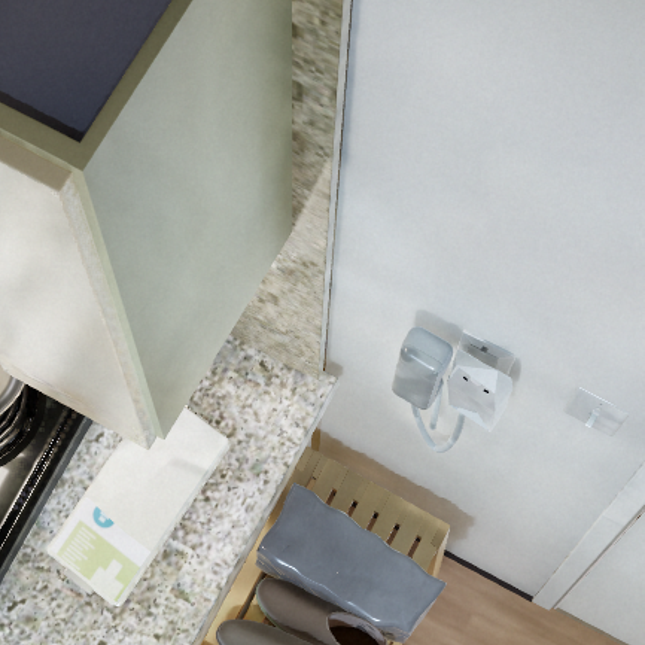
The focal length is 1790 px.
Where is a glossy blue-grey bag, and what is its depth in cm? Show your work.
Position in the image: (355, 583)
Endpoints: (274, 524), (429, 609)
Apparent size = sqrt((429 - 274)**2 + (609 - 524)**2) = 177 px
Physical size ~ 27.2 cm
Distance from the camera = focal length * physical size / apparent size = 1790 * 27.2 / 177 = 275.1 cm
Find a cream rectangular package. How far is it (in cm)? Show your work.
Position in the image: (130, 541)
Endpoints: (78, 585), (196, 414)
Apparent size = sqrt((196 - 78)**2 + (585 - 414)**2) = 208 px
Physical size ~ 29.7 cm
Distance from the camera = focal length * physical size / apparent size = 1790 * 29.7 / 208 = 255.6 cm
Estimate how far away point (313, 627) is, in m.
2.816
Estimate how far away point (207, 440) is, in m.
2.560
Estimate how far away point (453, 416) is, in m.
2.603
